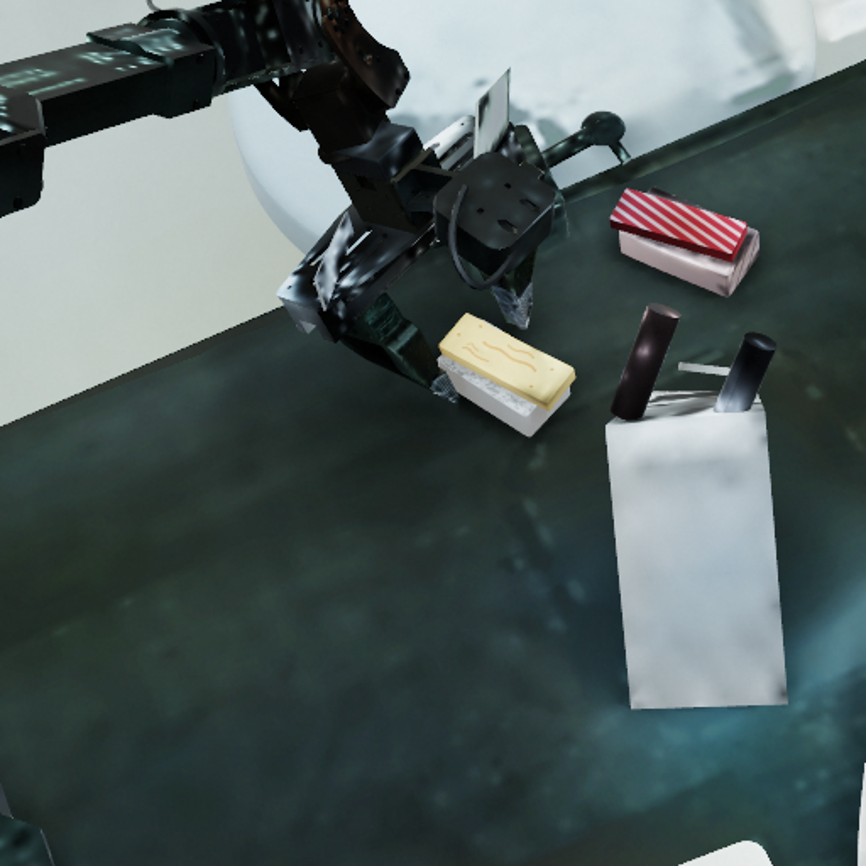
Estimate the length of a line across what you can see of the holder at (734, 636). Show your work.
True span ≈ 15.4 cm
Edges: (683, 390), (707, 706)
Span in pixels = √((707 - 683)² + (706 - 390)²) = 317 px
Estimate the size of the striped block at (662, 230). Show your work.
True span ≈ 8.2 cm
Edges: (614, 210), (750, 266)
Span in pixels = √((750 - 614)² + (266 - 210)²) = 147 px
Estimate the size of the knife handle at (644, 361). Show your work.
True span ≈ 5.6 cm
Edges: (623, 419), (665, 306)
Span in pixels = √((665 - 623)² + (419 - 306)²) = 121 px
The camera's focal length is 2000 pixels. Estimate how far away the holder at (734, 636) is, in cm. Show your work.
Distance from the camera = focal length · true span / span in pixels = 2000 · 15.4 / 317 = 97.2 cm
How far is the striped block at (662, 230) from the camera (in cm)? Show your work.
Distance from the camera = focal length · true span / span in pixels = 2000 · 8.2 / 147 = 111.6 cm
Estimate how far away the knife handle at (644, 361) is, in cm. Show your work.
Distance from the camera = focal length · true span / span in pixels = 2000 · 5.6 / 121 = 92.6 cm
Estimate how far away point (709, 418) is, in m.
0.91
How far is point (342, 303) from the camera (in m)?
1.01
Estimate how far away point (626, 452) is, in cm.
92.2
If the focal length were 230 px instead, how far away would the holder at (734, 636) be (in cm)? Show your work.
Distance from the camera = focal length · true span / span in pixels = 230 · 15.4 / 317 = 11.2 cm
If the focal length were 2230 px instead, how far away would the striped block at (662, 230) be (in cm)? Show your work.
Distance from the camera = focal length · true span / span in pixels = 2230 · 8.2 / 147 = 124.4 cm
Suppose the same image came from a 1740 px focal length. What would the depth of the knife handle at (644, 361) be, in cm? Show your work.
Distance from the camera = focal length · true span / span in pixels = 1740 · 5.6 / 121 = 80.5 cm
